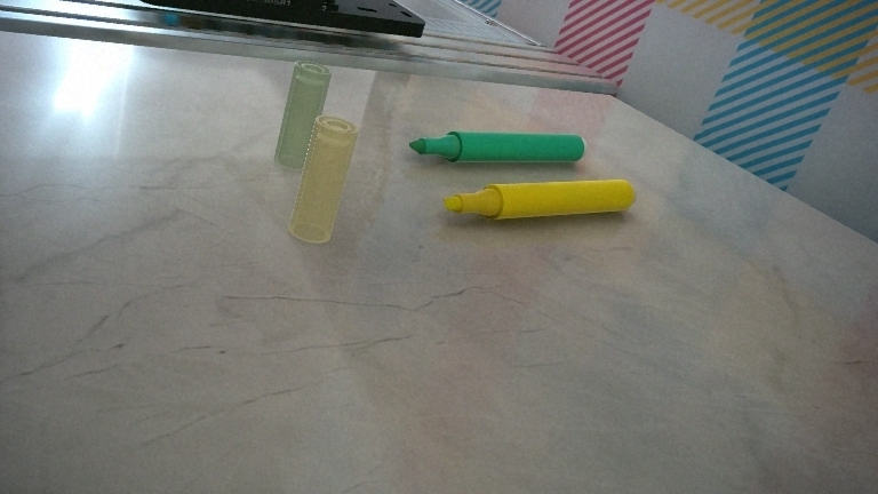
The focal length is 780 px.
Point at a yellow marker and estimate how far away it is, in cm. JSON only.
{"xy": [611, 199], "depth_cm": 37.4}
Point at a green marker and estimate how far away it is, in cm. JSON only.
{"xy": [549, 143], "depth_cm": 41.5}
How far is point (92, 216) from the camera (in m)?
0.242
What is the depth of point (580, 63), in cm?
72.5
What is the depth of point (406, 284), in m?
0.264
